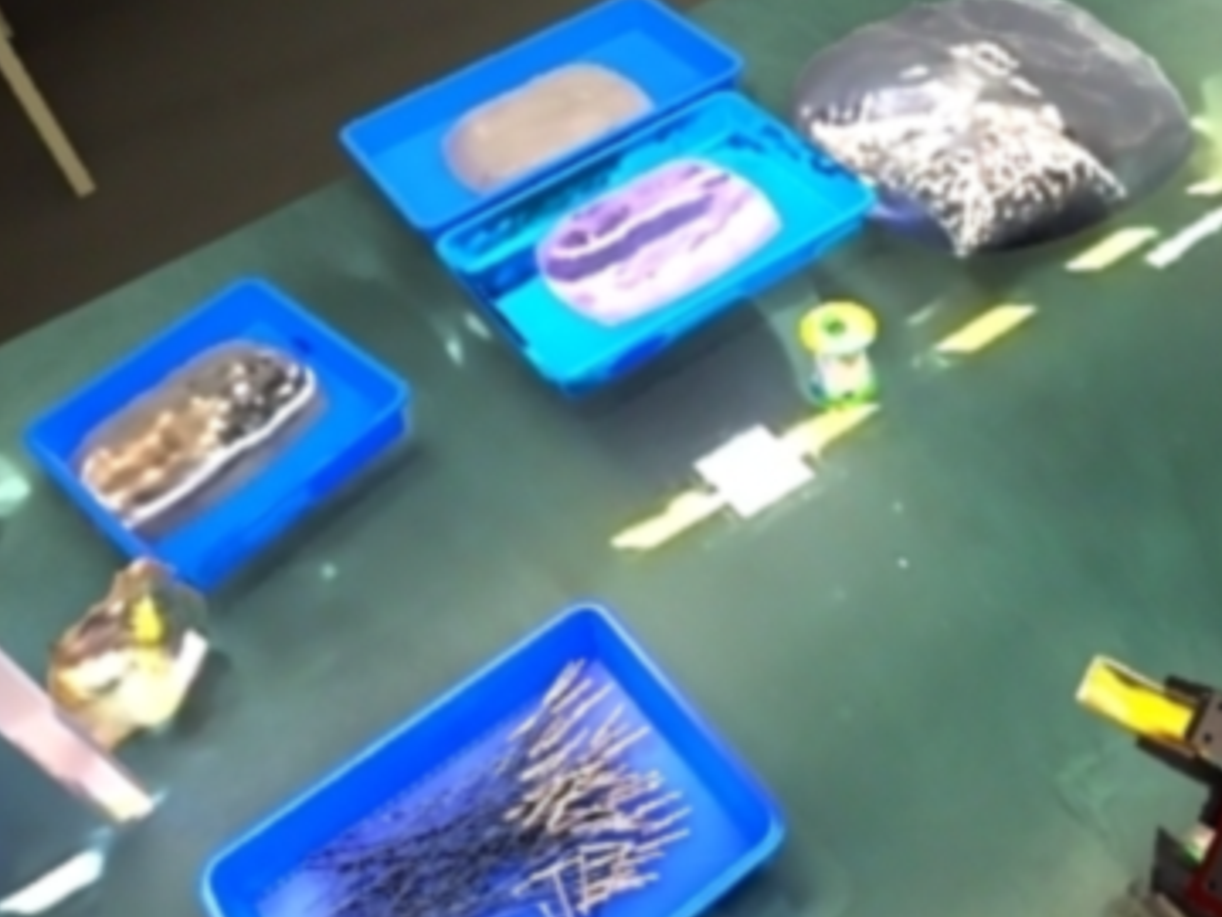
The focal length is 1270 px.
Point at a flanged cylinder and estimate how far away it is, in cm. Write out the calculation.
Position in the image: (836, 368)
Edges: (838, 303), (838, 410)
Size in pixels = 410 − 303 = 107 px
Physical size ≈ 10.5 cm
Distance from the camera = focal length × physical size / size in pixels = 1270 × 10.5 / 107 = 124.6 cm
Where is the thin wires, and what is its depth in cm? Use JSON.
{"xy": [544, 847], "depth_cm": 95.1}
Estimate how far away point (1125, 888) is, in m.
0.881
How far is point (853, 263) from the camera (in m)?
1.365
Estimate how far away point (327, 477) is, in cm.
123.5
